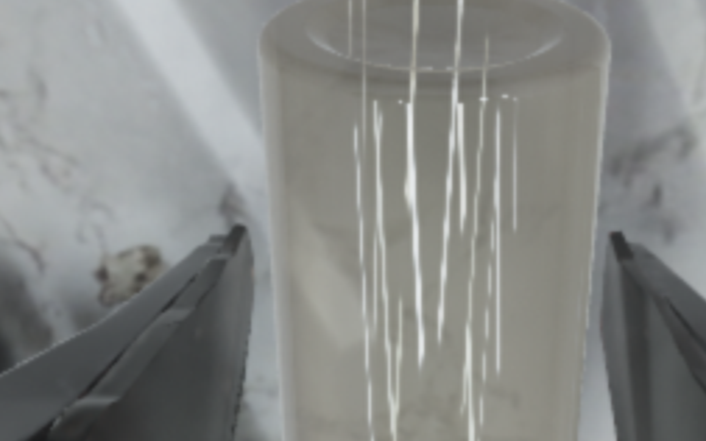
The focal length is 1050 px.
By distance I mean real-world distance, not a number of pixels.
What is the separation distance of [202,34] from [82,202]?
1.33 inches

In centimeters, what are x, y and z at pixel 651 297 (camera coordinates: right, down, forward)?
(3.5, 0.9, 12.1)

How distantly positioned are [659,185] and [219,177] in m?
0.066

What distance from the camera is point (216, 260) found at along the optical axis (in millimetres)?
136

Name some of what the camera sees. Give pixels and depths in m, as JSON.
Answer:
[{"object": "clear cylinder bottle", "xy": [403, 263], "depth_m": 0.116}]

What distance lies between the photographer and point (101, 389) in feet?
0.319

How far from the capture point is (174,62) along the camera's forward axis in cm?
15.2

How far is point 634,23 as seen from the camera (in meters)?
0.143

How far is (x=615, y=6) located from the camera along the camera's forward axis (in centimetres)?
14.2

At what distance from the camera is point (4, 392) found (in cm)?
9.6

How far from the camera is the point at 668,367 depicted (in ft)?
0.367

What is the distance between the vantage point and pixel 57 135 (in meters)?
0.159

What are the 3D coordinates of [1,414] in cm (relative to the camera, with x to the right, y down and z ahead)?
(-2.9, 1.6, 9.1)

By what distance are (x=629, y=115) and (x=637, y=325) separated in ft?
0.119

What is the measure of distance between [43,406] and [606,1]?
0.299 feet
